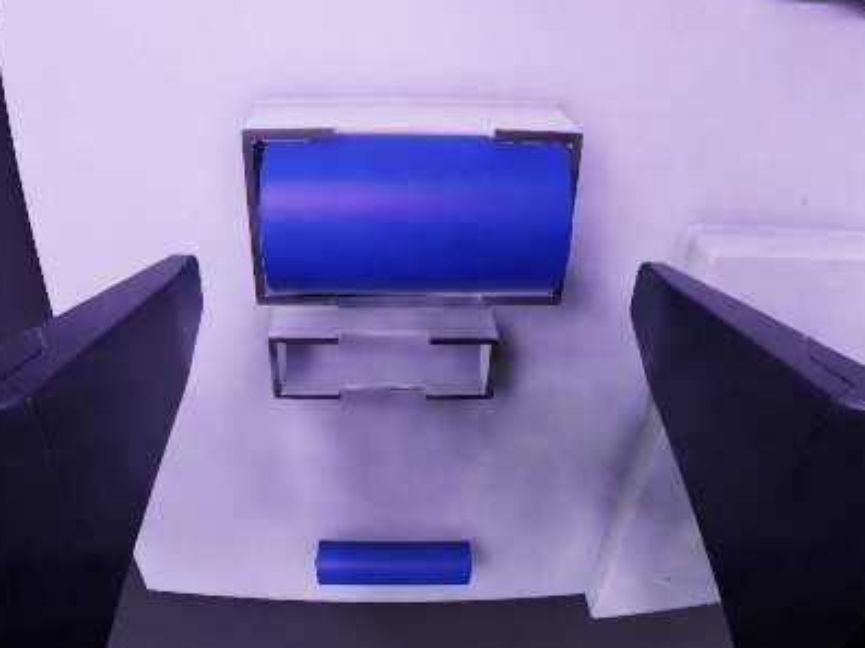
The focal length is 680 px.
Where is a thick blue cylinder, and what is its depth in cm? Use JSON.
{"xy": [510, 214], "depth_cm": 12.1}
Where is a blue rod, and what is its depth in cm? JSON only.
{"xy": [359, 559], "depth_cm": 20.3}
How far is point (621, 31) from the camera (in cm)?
13.3
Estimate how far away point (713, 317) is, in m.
0.09
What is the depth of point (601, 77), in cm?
13.8
